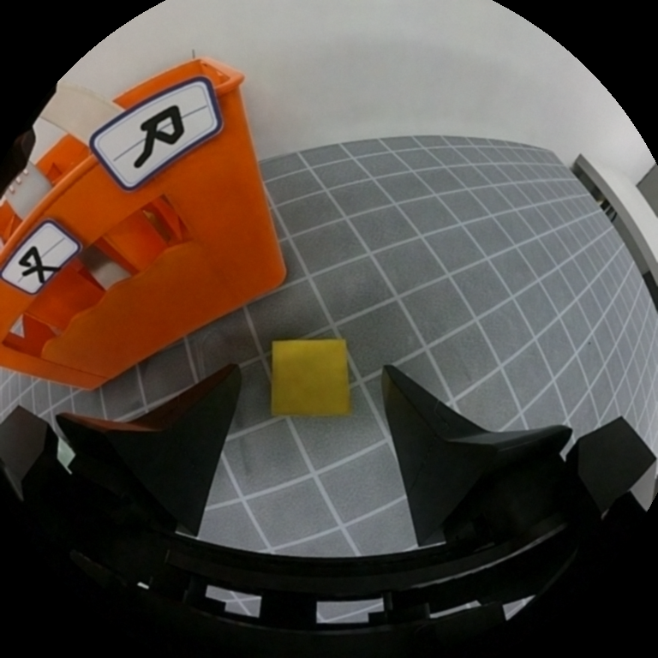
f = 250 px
Seen from the camera, of the surface at (484, 343) and the orange cutlery holder @ (166, 131) the further one is the surface at (484, 343).
The range from the camera to the surface at (117, 275) is 11.0 cm.
The estimated depth of the surface at (285, 311) from the camera is 16.1 cm.
